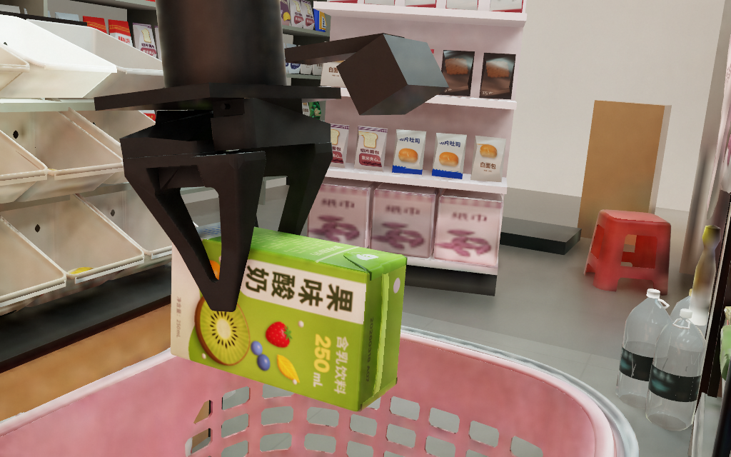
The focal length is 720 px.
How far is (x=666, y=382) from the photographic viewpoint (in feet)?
6.537

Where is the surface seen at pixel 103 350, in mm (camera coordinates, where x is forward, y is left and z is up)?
(1393, 510, -238)

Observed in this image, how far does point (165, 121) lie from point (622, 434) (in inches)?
12.38

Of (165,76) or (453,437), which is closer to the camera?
(165,76)

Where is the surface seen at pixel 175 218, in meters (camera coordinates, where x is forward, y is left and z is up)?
(0.327, 0.087, 0.005)

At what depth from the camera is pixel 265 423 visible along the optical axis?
1.892 m

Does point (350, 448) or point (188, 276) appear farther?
point (350, 448)

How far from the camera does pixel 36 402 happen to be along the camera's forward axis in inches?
49.34

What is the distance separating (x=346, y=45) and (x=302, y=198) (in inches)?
3.45

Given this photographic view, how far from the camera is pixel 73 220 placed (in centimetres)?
158.6

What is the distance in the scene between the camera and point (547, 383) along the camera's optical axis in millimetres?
481

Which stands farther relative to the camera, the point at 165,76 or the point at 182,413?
the point at 182,413

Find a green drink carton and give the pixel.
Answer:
(298, 323)

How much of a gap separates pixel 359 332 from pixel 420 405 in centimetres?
25.6

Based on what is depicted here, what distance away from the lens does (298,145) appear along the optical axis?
0.352 metres

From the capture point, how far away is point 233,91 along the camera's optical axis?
0.294m

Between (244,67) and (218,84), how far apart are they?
3.2 centimetres

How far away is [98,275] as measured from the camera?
1398 mm
